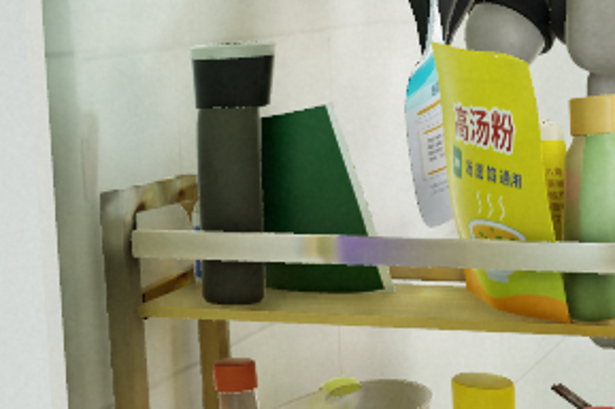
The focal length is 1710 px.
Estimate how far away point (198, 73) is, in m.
1.174
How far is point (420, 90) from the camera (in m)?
1.244
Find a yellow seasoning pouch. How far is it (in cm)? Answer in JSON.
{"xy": [509, 133], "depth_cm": 111.7}
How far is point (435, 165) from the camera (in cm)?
129.5
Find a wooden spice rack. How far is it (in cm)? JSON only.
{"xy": [126, 322], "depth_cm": 119.0}
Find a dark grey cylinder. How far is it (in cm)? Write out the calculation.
Location: (235, 211)
Opposite edges: (198, 171), (261, 168)
Apparent span = sqrt((261 - 198)**2 + (171 - 168)**2) = 63 px
Actual span ~ 4.4 cm
Distance = focal length * actual span / apparent span = 1710 * 4.4 / 63 = 119.4 cm
